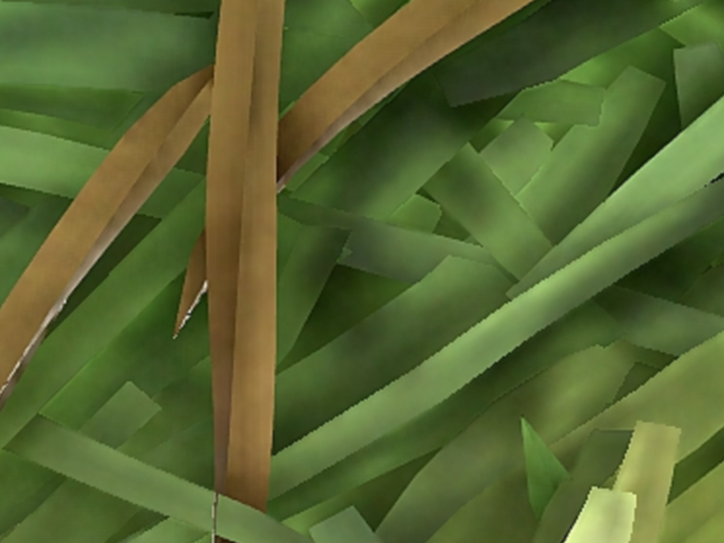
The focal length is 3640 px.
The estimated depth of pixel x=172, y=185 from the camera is 28.6 cm.
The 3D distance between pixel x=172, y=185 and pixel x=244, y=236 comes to 2.0 cm.
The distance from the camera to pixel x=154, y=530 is 25.8 cm.
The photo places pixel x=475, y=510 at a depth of 26.2 cm.
